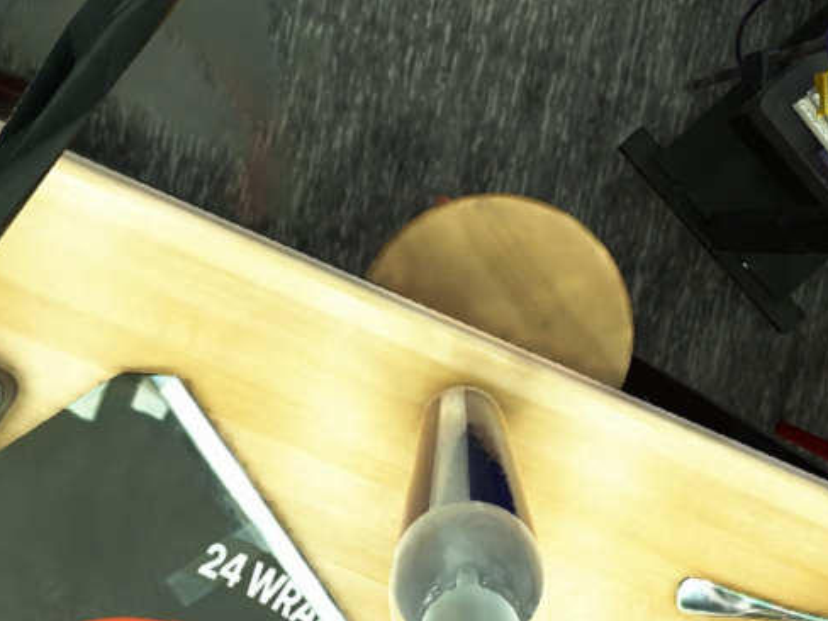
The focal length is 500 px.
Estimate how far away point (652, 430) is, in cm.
29.1
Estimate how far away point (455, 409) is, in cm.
24.2
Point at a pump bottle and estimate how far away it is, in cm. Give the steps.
Location: (479, 533)
Edge pixels: (388, 599), (547, 599)
Size in the image = 547 - 388 = 159 px
Physical size ≈ 4.4 cm
Depth = focal length * physical size / size in the image = 500 * 4.4 / 159 = 13.8 cm
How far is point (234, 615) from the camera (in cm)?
28.4
